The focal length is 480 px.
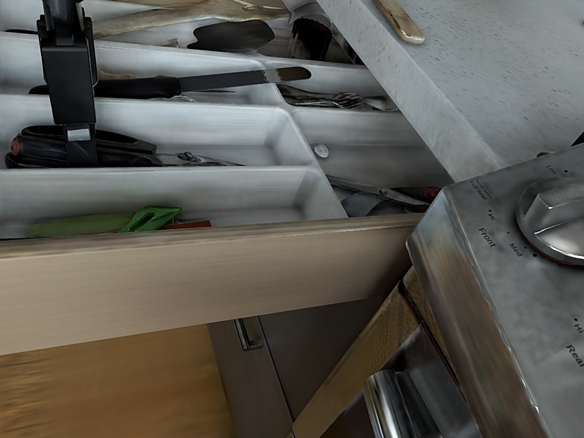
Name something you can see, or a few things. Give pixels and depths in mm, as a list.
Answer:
- wooden turner (117, 27): 528 mm
- open drawer (195, 266): 307 mm
- black turner (214, 36): 566 mm
- knife (181, 84): 479 mm

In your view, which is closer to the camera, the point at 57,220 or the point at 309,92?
the point at 57,220

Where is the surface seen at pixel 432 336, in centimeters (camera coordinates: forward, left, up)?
(32.9, -9.6, -8.0)

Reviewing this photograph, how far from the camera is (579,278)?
9.36 inches

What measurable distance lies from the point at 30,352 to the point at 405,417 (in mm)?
976

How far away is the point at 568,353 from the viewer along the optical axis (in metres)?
0.21

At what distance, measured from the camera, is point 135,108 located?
43.7 cm

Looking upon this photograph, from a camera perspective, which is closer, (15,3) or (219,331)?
(15,3)

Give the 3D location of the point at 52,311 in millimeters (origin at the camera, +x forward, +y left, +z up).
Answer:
(292, 146, -56)

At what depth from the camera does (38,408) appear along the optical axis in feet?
3.18

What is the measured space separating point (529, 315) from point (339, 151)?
352 mm

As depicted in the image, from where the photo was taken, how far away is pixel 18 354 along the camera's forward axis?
1.03 meters

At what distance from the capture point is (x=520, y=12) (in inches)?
23.18

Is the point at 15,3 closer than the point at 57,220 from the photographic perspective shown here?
No

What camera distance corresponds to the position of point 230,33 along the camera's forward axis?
0.58 meters

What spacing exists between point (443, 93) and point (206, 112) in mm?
223

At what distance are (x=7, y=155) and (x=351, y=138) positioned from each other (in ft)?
1.14

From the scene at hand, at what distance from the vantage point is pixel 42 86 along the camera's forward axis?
0.43 metres
